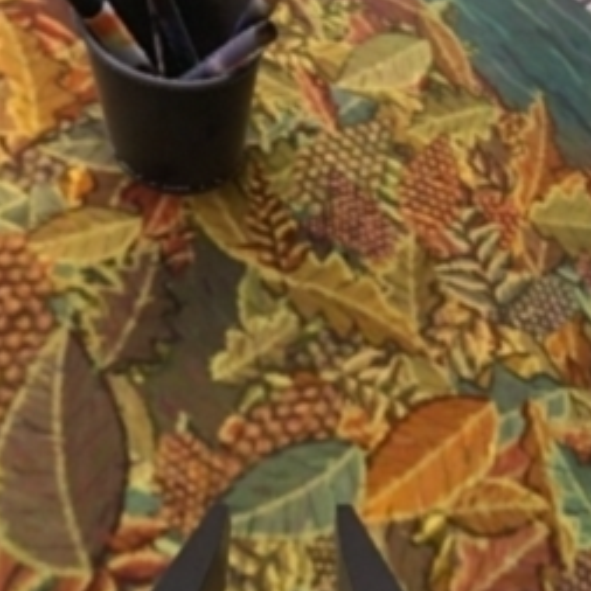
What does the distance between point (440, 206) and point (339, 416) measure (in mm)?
156

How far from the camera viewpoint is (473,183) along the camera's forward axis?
0.339 metres

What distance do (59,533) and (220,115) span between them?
0.667ft

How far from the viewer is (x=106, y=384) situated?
236mm

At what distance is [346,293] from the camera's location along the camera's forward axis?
0.284 metres

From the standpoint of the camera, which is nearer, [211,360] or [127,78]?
[127,78]

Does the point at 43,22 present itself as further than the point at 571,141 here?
No

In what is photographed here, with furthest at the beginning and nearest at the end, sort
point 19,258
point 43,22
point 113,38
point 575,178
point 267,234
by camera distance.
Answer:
point 575,178 > point 43,22 > point 267,234 > point 19,258 > point 113,38

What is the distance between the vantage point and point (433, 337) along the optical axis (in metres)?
0.283

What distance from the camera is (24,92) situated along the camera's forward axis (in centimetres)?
29.8

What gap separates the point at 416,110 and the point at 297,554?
294 millimetres

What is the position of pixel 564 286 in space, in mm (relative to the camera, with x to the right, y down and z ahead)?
(174, -3, 318)

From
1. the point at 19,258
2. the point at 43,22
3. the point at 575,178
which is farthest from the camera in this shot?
the point at 575,178

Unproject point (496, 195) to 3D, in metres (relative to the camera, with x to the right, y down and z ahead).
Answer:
(0.135, -0.064, 0.338)

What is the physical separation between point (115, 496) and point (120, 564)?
29mm

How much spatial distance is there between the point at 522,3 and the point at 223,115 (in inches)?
12.69

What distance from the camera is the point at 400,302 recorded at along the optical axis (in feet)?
0.947

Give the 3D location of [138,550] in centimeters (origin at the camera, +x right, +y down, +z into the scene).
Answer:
(-7.0, 11.5, 20.8)

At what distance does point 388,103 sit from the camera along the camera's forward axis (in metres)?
0.353

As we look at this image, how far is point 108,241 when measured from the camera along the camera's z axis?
10.59 inches

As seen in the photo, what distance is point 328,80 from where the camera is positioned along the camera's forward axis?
13.79 inches

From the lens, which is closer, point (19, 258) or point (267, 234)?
point (19, 258)

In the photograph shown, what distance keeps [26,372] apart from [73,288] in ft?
0.157
